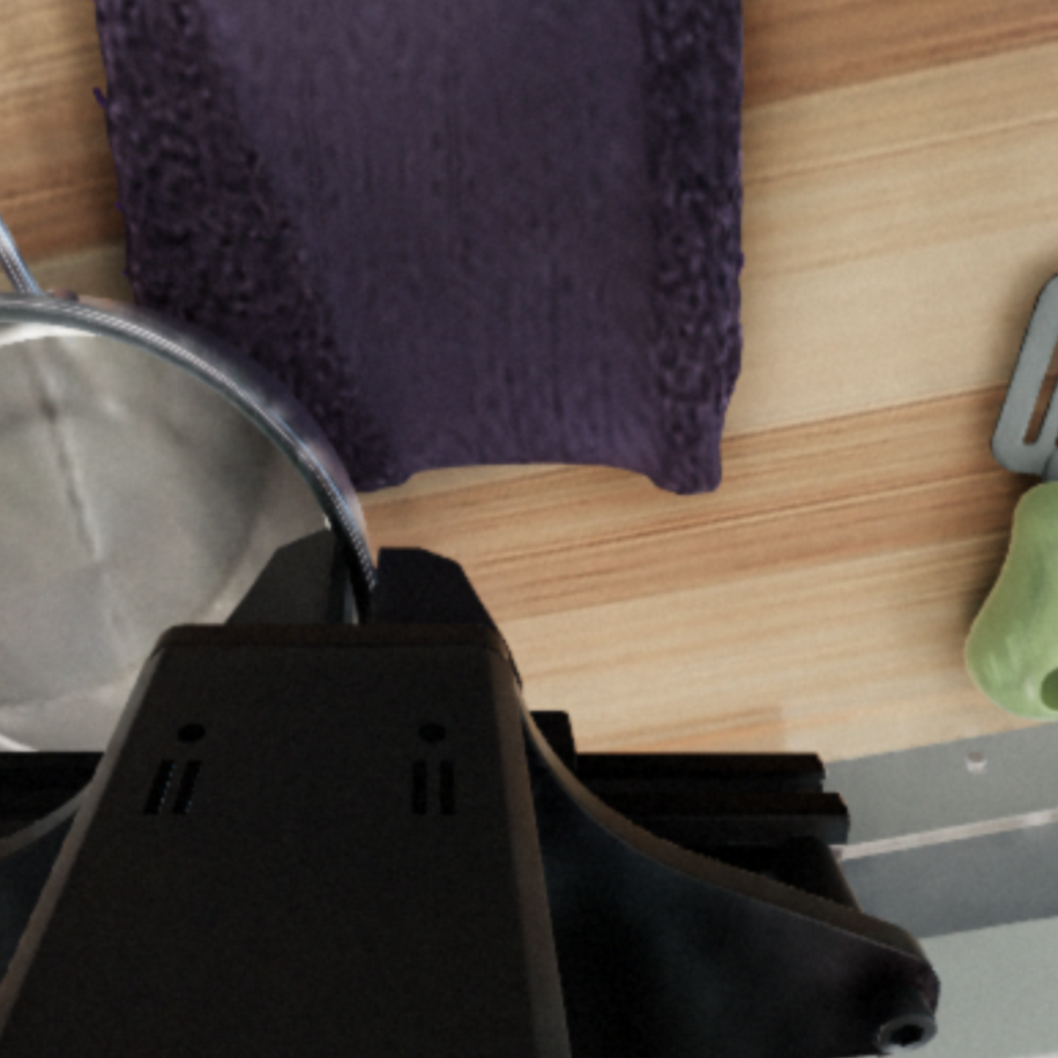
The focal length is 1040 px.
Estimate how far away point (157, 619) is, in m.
0.168
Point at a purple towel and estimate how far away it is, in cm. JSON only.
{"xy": [419, 170], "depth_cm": 17.2}
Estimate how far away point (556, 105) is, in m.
0.169
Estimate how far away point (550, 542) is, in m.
0.205
